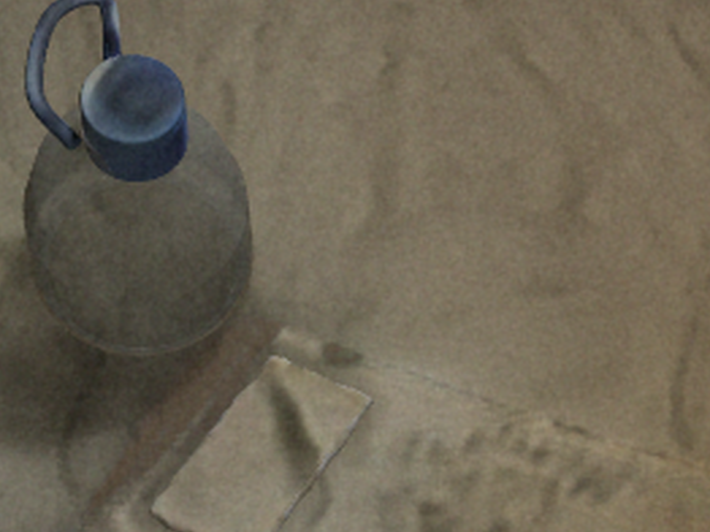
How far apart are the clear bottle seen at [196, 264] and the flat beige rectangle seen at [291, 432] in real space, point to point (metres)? Around 0.07 metres
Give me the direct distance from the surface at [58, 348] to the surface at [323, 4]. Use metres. Around 0.16 metres
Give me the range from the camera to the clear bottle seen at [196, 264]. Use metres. Around 1.97 metres
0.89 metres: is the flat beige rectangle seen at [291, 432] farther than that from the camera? Yep
